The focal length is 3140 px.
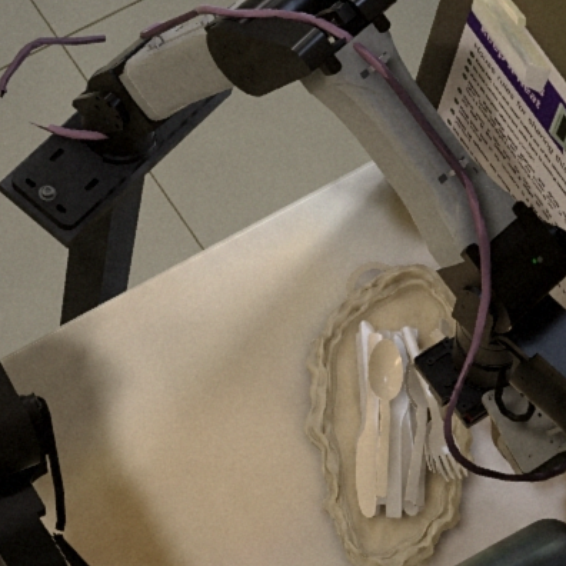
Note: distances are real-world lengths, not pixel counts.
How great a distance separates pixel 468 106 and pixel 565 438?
0.274 metres

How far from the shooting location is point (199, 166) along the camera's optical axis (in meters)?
3.696

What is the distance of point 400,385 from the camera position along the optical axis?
2596 millimetres

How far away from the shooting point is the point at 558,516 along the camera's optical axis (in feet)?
8.456

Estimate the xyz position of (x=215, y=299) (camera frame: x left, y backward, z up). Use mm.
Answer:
(57, -2629, -14)

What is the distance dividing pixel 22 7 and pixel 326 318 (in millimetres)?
1236

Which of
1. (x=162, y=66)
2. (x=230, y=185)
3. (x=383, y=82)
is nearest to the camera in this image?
(x=383, y=82)

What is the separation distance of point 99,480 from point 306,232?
29.1cm

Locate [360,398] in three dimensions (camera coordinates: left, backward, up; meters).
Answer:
(-0.064, -2.595, -0.095)

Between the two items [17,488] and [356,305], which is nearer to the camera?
[17,488]

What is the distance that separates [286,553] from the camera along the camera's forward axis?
2.535m

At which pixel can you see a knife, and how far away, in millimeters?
(363, 458), 2567 millimeters

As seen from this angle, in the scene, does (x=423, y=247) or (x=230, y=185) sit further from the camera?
(x=230, y=185)

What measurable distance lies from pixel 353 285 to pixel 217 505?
0.233 meters

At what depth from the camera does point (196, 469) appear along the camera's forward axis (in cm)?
255.9

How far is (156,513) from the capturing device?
8.325ft

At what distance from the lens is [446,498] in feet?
8.410

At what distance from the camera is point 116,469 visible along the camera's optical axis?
2551 mm

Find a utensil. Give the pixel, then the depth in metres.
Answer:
(422, 405), 2.586 metres
